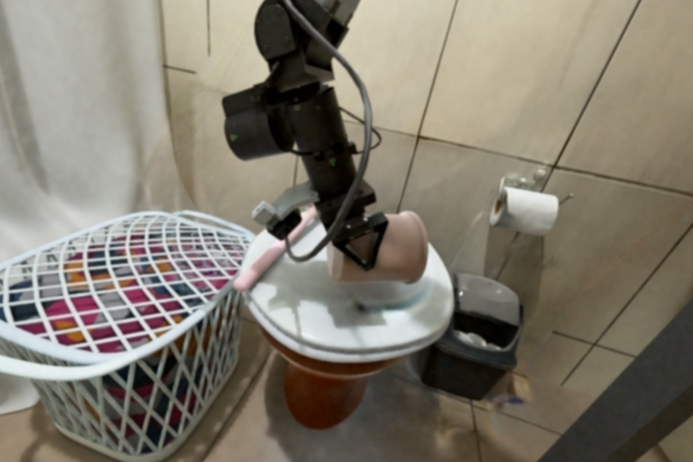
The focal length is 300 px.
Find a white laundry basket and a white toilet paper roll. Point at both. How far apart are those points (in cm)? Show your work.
White laundry basket: at (132, 456), depth ~ 53.4 cm
White toilet paper roll: at (529, 204), depth ~ 63.7 cm
Gap in the image plane ~ 91.4 cm
Depth gap = 63.7 - 53.4 = 10.3 cm
Straight-line distance = sqrt(gap in the image plane**2 + depth gap**2) = sqrt(91.4**2 + 10.3**2) = 92.0 cm
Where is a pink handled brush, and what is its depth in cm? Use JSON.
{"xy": [266, 258], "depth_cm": 45.7}
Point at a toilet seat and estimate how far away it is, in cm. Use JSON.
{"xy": [333, 356], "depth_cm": 37.3}
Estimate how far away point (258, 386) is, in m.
0.73
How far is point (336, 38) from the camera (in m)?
0.30
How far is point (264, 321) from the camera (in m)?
0.40
